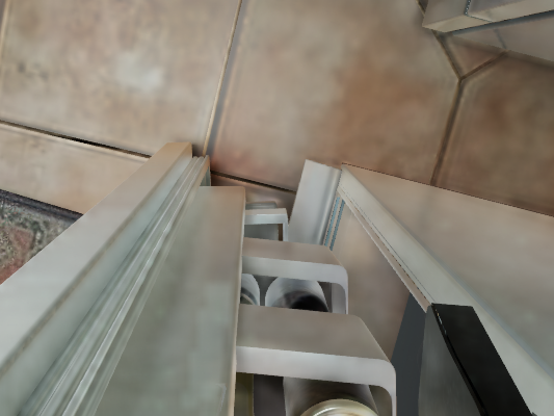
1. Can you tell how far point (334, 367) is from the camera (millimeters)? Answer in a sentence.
The depth of point (334, 367) is 446 mm.
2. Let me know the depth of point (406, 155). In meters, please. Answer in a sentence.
The distance between the lens and point (406, 155) is 1.119 m.
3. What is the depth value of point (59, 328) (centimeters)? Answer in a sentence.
The distance between the lens and point (59, 328) is 31.8 cm.
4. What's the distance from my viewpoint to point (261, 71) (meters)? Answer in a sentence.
In this image, the depth of point (261, 71) is roughly 1.090 m.
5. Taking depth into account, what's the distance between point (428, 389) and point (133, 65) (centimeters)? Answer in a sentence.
The distance separating point (428, 389) and point (133, 65) is roughly 103.0 cm.
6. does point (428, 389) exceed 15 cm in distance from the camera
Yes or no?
no
